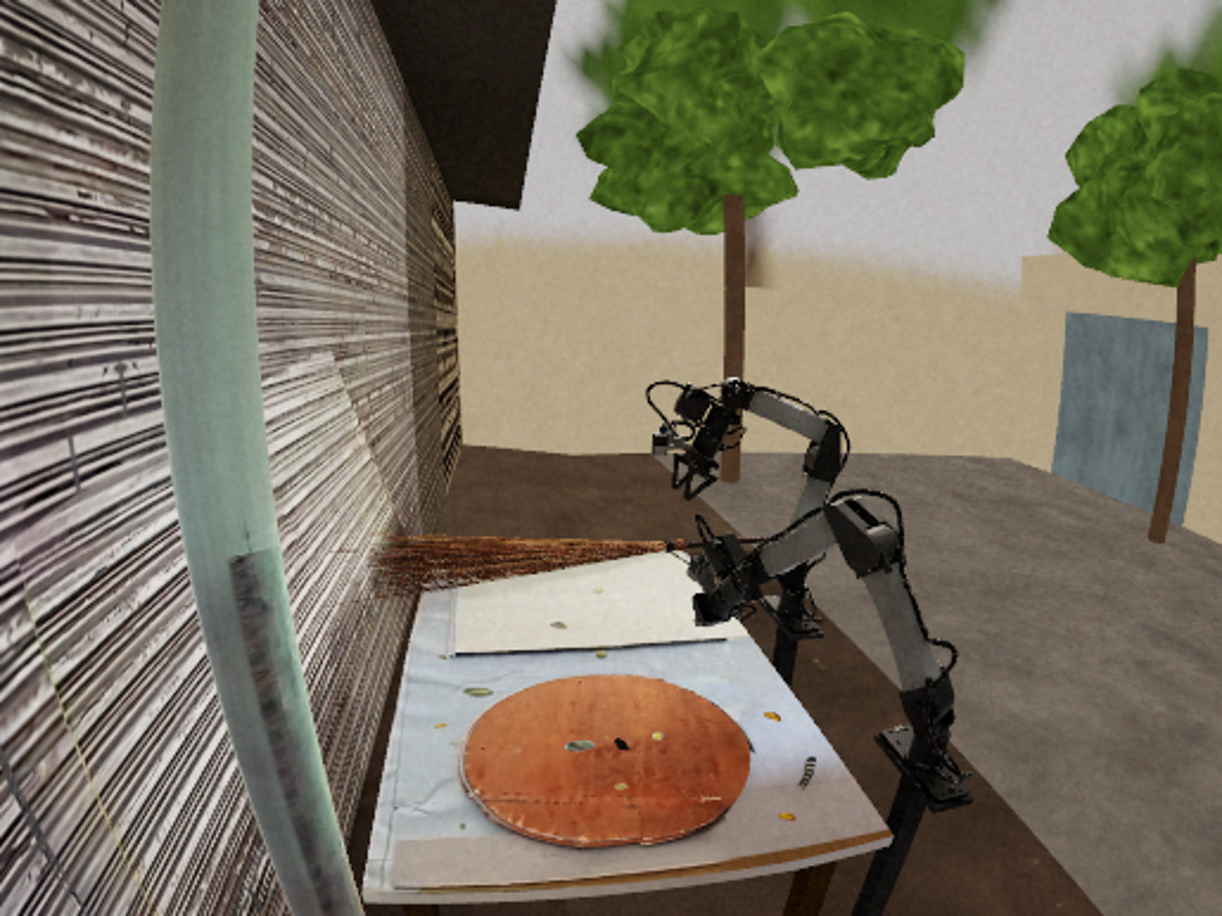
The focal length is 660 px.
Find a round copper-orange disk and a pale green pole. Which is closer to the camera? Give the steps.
Round copper-orange disk: pixel (549, 808), depth ≈ 92.4 cm
Pale green pole: pixel (233, 620), depth ≈ 52.5 cm
Compare the depths: 52.5 < 92.4
Closer to the camera: pale green pole
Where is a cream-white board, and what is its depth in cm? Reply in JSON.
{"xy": [639, 587], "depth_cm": 170.0}
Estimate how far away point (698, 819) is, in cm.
88.4
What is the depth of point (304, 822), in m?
0.61
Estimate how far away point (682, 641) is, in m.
1.41
